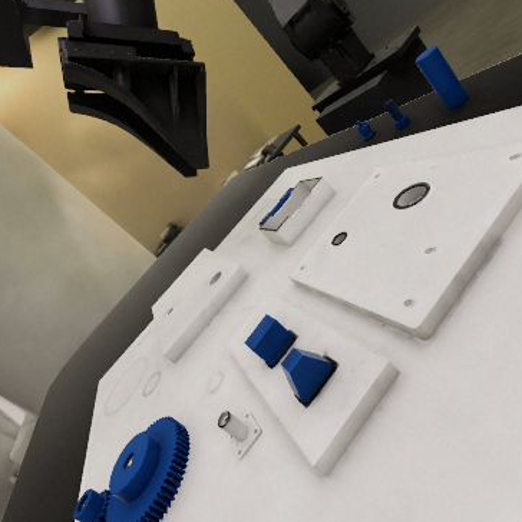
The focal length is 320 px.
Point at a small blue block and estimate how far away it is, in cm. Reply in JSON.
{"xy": [301, 373], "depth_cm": 13.9}
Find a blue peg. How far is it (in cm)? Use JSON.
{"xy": [453, 98], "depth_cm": 25.0}
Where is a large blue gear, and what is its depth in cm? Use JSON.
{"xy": [134, 508], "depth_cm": 17.4}
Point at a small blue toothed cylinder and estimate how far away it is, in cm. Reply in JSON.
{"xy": [93, 504], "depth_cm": 19.3}
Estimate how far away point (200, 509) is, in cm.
15.5
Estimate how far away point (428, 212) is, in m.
0.17
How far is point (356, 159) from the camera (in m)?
0.31
